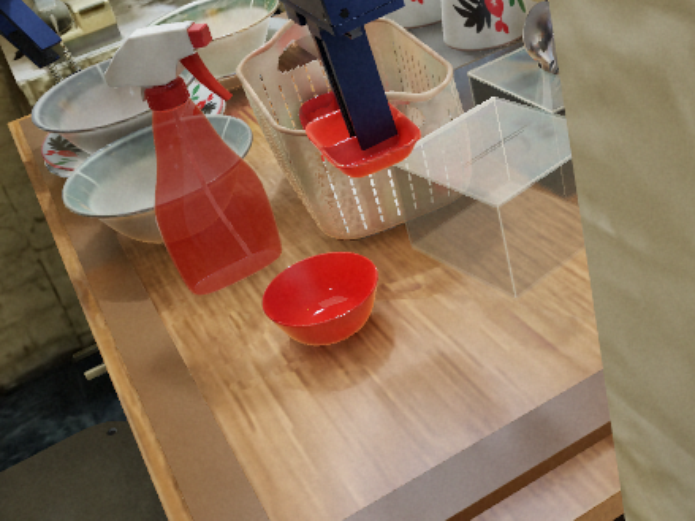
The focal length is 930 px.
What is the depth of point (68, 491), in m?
1.082
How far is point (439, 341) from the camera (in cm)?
64.9
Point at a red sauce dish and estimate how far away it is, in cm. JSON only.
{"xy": [341, 154], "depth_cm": 61.2}
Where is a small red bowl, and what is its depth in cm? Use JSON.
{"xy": [331, 300], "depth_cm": 70.6}
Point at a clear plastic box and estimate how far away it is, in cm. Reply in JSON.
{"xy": [546, 209], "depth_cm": 65.7}
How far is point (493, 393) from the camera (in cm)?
59.4
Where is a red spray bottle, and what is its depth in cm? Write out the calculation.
Location: (195, 197)
Opposite edges: (155, 213), (256, 172)
Size in the image = √((256 - 155)² + (213 - 172)²) = 109 px
Real size ≈ 8.5 cm
Distance from the camera = focal length · real size / size in the image = 930 · 8.5 / 109 = 72.5 cm
